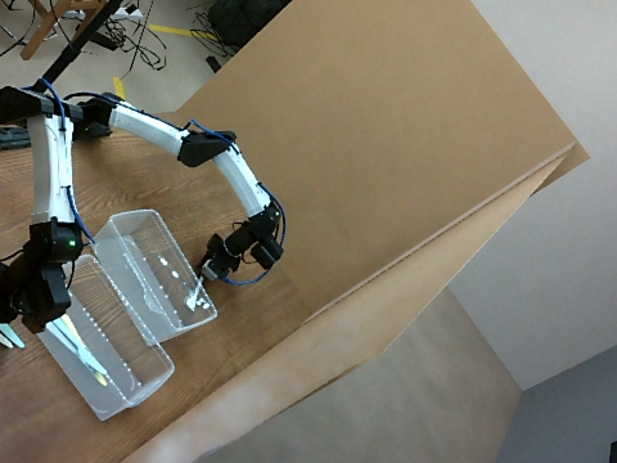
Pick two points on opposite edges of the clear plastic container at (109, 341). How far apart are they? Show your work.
Actual size: about 19.7 cm
Edges: (60, 366), (134, 311)
Size in the image = sqrt((134 - 60)^2 + (366 - 311)^2) = 92 px
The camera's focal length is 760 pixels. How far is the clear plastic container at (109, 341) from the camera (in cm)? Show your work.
Distance from the camera = focal length * actual size / size in the image = 760 * 19.7 / 92 = 162.7 cm
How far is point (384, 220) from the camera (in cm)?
219.2
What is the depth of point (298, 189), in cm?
230.4
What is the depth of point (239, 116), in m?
2.355
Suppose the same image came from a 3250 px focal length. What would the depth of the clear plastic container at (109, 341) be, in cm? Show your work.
Distance from the camera = focal length * actual size / size in the image = 3250 * 19.7 / 92 = 695.9 cm
